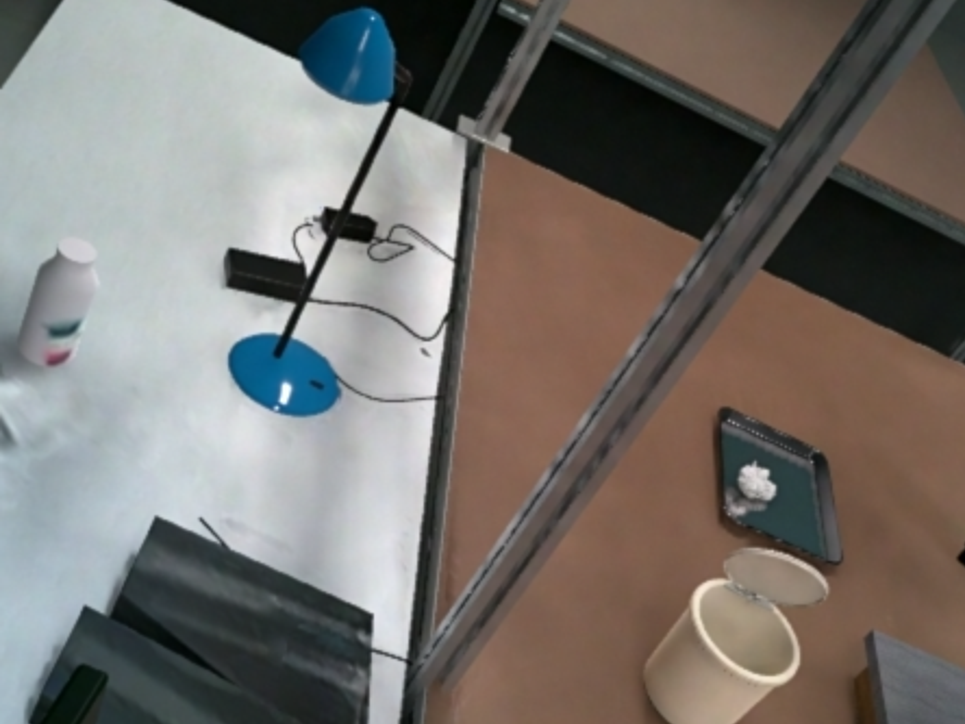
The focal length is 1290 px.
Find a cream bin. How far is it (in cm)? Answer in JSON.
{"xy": [705, 698], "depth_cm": 144.8}
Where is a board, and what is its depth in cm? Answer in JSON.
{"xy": [959, 707], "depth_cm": 164.6}
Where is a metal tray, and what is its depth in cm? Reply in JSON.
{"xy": [811, 529], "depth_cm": 191.5}
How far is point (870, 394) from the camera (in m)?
2.315
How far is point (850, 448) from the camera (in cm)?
214.3
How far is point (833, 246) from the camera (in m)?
3.417
